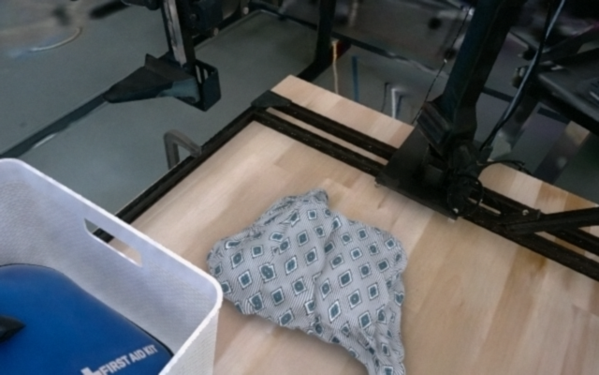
1. I want to know how far the point at x=379, y=314 is from the camera.
57 centimetres
2. which of the point at x=236, y=164 and the point at x=60, y=222 does the camera see from farther away
The point at x=236, y=164
3. Is the grey patterned cloth near x=321, y=282 less than 25 centimetres out from the lens?
No
4. depth of the point at x=304, y=305
57 centimetres
5. The point at x=218, y=325 vs the point at x=229, y=111, which is nearer the lens?
The point at x=218, y=325
6. So how far away from us is the point at x=338, y=188 in this picture?
79 centimetres
7. Tell me the distance between the grey patterned cloth near x=321, y=282 and the point at x=338, y=188.
25 centimetres
